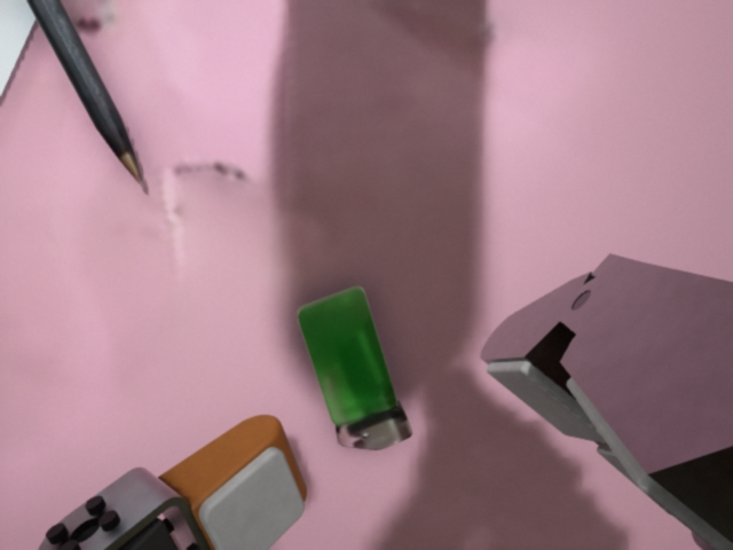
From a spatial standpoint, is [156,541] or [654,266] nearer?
[654,266]

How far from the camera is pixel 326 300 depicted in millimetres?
210

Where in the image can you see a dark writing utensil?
(79, 60)

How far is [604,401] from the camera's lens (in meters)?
0.070

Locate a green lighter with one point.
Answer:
[375,422]

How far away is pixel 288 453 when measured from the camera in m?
0.138

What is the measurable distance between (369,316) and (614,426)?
0.151 m

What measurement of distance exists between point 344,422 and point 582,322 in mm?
149

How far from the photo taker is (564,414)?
0.114 meters

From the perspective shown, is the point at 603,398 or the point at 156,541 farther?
the point at 156,541

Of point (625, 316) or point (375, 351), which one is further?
point (375, 351)

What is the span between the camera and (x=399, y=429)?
0.746 ft

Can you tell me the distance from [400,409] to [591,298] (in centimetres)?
14.2

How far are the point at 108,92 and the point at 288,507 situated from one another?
0.494ft

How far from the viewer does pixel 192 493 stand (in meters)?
0.121

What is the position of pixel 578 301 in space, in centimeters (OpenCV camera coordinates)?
(4.1, 0.5, 10.1)

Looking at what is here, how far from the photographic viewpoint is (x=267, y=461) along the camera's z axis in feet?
0.420

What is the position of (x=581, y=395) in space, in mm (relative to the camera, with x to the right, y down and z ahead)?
(34, 19, 81)

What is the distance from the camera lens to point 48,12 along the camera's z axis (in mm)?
170
